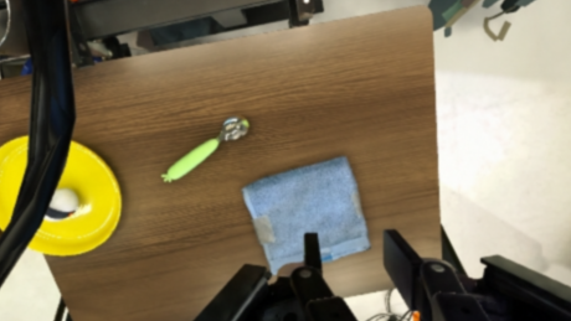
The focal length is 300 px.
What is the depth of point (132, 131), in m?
0.42
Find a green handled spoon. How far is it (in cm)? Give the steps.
Position in the image: (232, 127)
Edges: (161, 176), (246, 120)
Apparent size = √((246 − 161)² + (176 − 120)²) = 102 px
True size ≈ 14.8 cm
Distance = focal length × true size ÷ apparent size = 300 × 14.8 ÷ 102 = 43.5 cm
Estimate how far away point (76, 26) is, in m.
0.34
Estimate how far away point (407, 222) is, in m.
0.48
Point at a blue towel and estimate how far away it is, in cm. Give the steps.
Position in the image: (334, 210)
Edges: (255, 231), (359, 202)
Apparent size = √((359 − 255)² + (231 − 202)²) = 108 px
True size ≈ 16.8 cm
Distance = focal length × true size ÷ apparent size = 300 × 16.8 ÷ 108 = 46.7 cm
